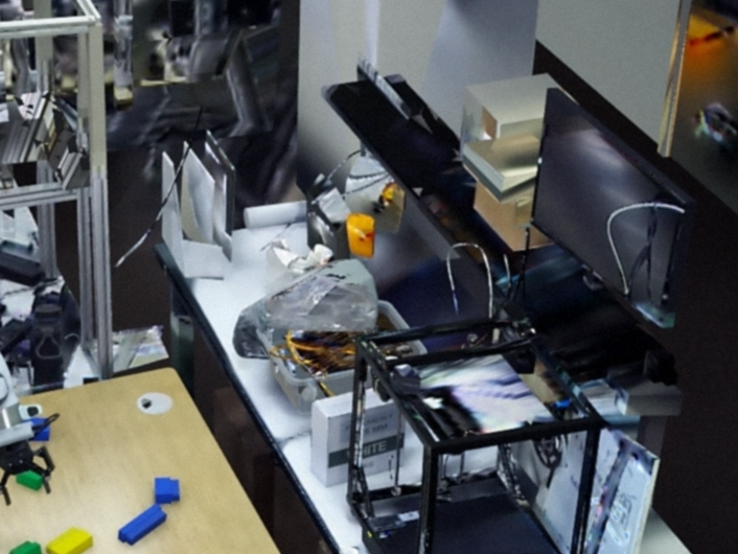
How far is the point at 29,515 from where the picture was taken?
4180 millimetres

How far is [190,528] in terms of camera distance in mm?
4168

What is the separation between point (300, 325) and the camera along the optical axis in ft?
14.352

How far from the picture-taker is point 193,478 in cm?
432.6

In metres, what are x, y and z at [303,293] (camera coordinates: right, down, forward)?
(-0.159, 0.040, 4.334)

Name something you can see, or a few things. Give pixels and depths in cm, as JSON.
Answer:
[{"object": "clear plastic bag", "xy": [291, 307], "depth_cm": 434.2}]

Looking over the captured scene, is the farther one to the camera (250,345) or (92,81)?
(250,345)

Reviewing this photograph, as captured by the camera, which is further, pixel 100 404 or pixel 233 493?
pixel 100 404

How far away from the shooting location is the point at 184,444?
4.437m

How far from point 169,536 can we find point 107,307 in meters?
0.704

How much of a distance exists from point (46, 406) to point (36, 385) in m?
0.184

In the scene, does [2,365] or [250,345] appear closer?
[2,365]

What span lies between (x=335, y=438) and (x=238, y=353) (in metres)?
0.540

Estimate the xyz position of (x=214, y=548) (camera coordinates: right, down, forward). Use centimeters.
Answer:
(-35.7, 62.9, 411.2)

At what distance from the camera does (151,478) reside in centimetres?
431.9

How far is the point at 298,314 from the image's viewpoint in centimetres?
435.6

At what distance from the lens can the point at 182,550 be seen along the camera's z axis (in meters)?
4.101

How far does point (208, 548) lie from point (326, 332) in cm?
71.3
